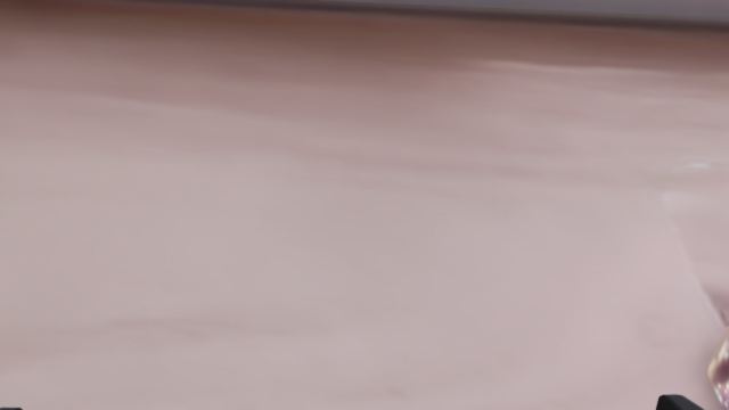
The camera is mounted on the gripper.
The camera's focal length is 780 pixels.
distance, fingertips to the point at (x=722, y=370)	9 inches
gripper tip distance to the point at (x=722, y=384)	9 inches
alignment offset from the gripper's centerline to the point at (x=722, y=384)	right by 5 inches, down by 4 inches
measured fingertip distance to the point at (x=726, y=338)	9 inches
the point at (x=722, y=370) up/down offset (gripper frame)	down by 4 inches
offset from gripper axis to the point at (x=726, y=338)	right by 5 inches, down by 4 inches
